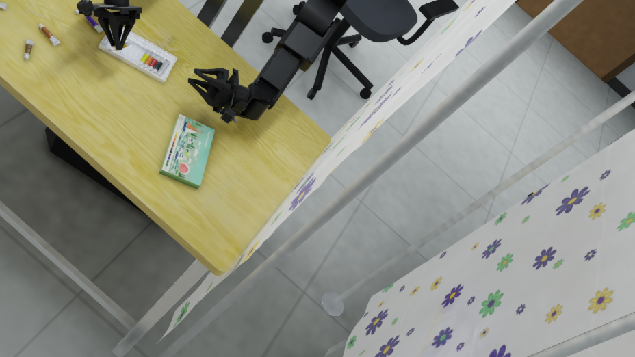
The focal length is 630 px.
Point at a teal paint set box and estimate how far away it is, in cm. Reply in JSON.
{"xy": [185, 169], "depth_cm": 147.5}
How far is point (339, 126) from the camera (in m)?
3.06
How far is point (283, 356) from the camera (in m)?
2.21
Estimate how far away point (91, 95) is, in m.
1.48
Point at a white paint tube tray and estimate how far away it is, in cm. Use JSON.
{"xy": [139, 48], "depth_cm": 163.5}
